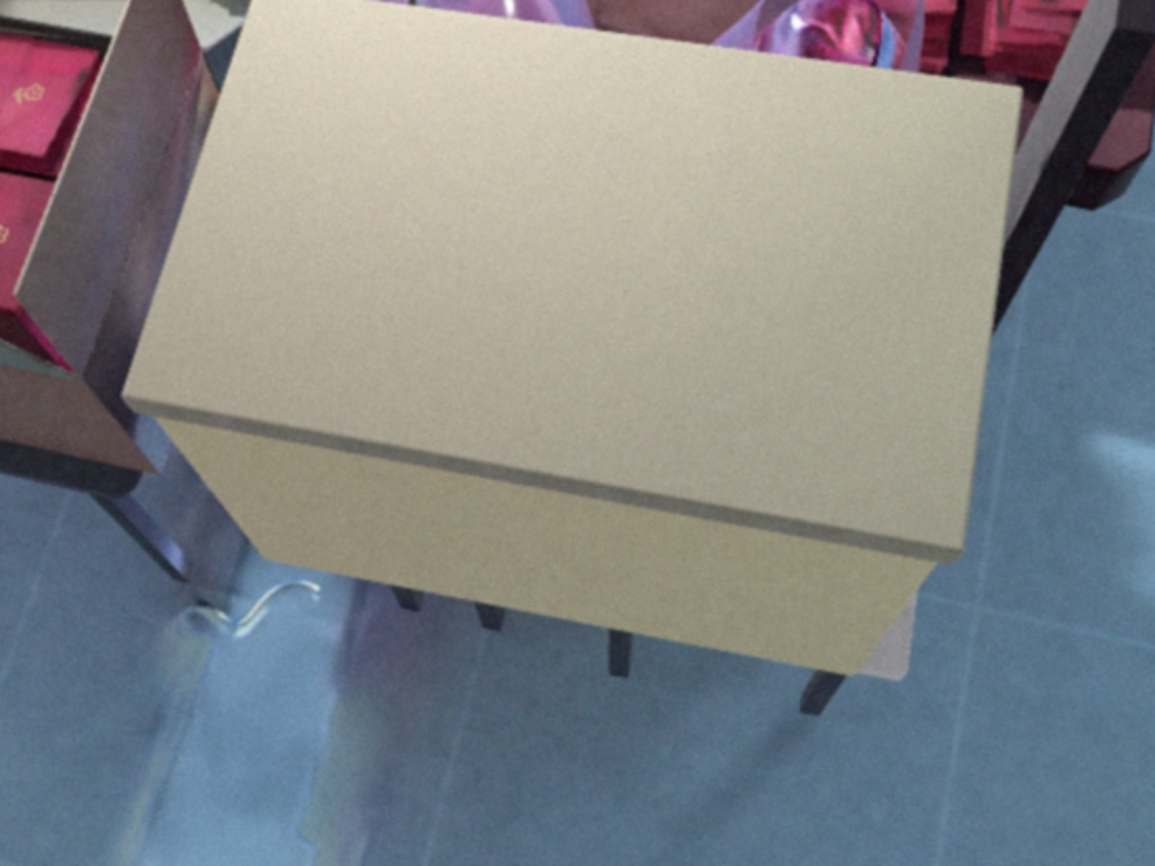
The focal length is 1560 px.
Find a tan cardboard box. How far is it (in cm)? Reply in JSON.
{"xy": [800, 303], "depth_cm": 111.7}
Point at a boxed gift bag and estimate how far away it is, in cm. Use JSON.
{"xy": [24, 71], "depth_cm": 156.9}
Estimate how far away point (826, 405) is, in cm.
109.1
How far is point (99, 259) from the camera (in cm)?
139.8
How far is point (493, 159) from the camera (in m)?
1.18
